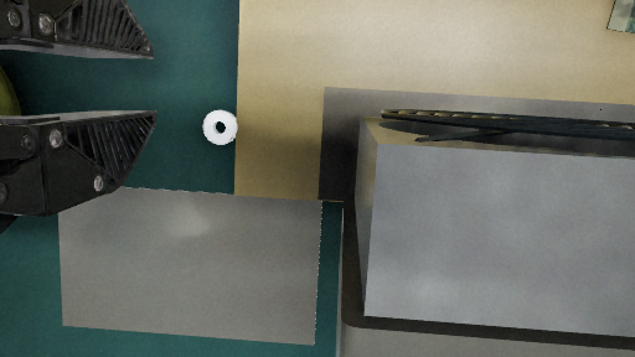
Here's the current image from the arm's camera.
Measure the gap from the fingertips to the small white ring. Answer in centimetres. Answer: 4.9
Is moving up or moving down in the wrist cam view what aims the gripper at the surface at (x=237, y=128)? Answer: down
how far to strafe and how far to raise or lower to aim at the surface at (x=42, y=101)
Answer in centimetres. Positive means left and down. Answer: (6.0, 0.1)
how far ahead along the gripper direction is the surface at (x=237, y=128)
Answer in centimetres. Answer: 3.7
